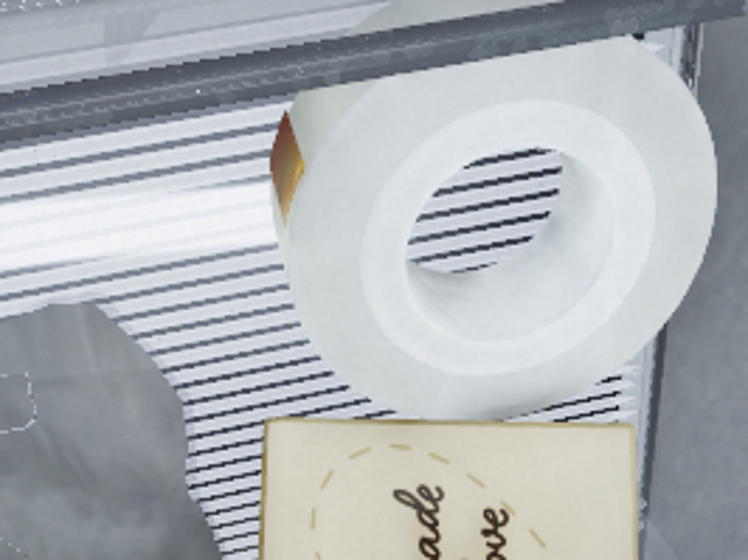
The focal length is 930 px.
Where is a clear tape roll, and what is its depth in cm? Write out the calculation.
Location: (622, 251)
Edge pixels: (287, 275), (716, 201)
Size in pixels = √((716 - 287)² + (275 - 201)²) = 435 px
Actual size ≈ 5.3 cm
Distance from the camera = focal length · actual size / size in pixels = 930 · 5.3 / 435 = 11.3 cm
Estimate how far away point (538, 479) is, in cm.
12.4
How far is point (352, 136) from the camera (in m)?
0.10
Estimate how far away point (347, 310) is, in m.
0.11
